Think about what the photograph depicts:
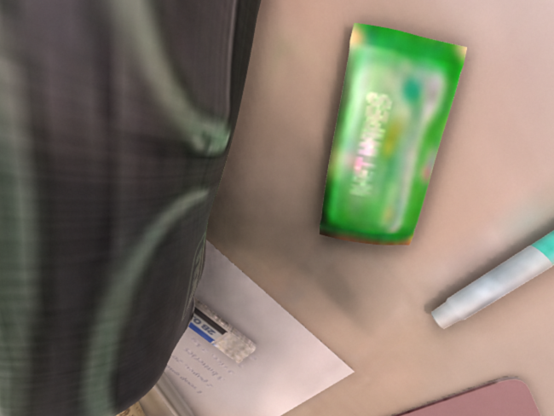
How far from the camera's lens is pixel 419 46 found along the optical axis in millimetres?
106

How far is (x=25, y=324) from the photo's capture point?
77 mm

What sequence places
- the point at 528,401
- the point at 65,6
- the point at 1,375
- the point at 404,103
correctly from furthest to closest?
the point at 528,401
the point at 404,103
the point at 1,375
the point at 65,6

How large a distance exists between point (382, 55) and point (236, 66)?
6.0 centimetres

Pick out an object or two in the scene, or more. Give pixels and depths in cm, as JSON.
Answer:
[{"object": "green packet", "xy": [397, 128], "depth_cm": 10.9}]

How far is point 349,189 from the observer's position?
0.390 ft

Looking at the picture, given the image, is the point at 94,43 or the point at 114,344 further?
the point at 114,344

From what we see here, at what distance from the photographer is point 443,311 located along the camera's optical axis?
5.04 inches

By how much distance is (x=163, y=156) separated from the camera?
7.7cm

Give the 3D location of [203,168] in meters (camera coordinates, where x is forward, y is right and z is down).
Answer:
(0.099, -0.023, -0.013)

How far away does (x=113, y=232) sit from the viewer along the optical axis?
0.248 feet

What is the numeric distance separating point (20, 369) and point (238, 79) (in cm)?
11.7

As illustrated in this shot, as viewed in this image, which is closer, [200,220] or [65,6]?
[65,6]

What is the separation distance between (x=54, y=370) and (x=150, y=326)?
0.026 meters

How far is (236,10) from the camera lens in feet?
0.313

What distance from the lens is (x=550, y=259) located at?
103 millimetres

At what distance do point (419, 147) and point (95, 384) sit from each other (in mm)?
157

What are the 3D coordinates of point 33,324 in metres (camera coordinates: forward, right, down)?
(0.077, -0.061, 0.032)
